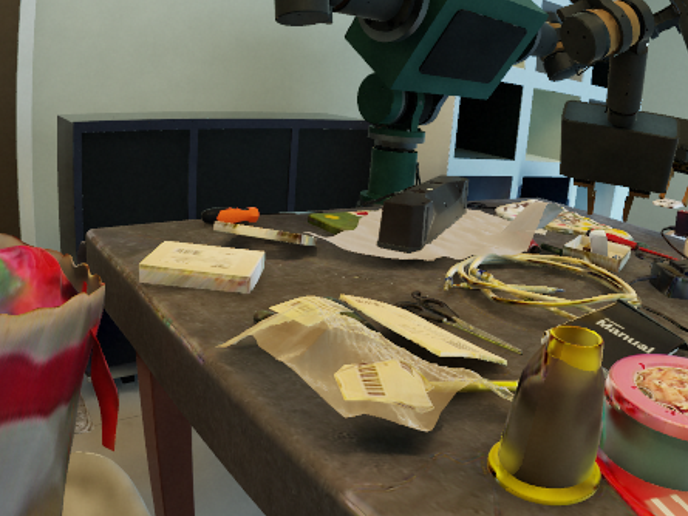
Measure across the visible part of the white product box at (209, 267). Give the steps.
Physical size ≈ 11.8 cm
Endpoints: (142, 260), (260, 273)
Size in the image = √((260 − 142)² + (273 − 260)²) = 119 px
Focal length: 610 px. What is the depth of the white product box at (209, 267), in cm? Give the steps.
Distance from the camera = focal length × physical size / size in the image = 610 × 11.8 / 119 = 60.5 cm
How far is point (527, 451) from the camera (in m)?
0.304
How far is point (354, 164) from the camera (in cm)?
201.0
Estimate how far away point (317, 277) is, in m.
0.629
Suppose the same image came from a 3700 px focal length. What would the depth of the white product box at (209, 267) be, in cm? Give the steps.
Distance from the camera = focal length × physical size / size in the image = 3700 × 11.8 / 119 = 366.9 cm
